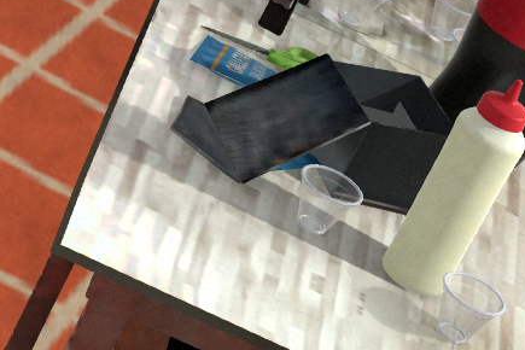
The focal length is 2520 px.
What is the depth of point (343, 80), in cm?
204.6
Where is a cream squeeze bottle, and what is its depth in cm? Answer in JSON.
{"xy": [420, 258], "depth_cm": 192.9}
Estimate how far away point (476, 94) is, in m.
2.142
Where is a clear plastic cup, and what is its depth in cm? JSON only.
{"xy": [472, 309], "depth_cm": 187.0}
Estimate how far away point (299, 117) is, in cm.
201.6
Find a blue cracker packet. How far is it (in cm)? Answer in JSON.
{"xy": [220, 56], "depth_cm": 214.2}
